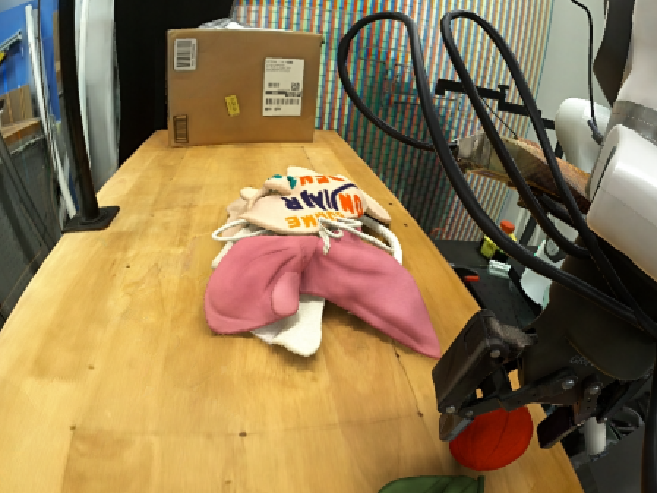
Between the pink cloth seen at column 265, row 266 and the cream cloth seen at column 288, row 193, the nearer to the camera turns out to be the pink cloth.
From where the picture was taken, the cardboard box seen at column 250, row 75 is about 73.8 centimetres away.
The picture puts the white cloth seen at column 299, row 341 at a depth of 27.9 centimetres.
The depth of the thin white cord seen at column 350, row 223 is 37.5 centimetres.
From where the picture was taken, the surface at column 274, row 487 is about 18.7 centimetres away.
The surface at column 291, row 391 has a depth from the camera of 26.1 centimetres.
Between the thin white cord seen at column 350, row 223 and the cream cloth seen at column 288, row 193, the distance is 9.6 centimetres.
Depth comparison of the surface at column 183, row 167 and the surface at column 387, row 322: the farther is the surface at column 183, row 167.
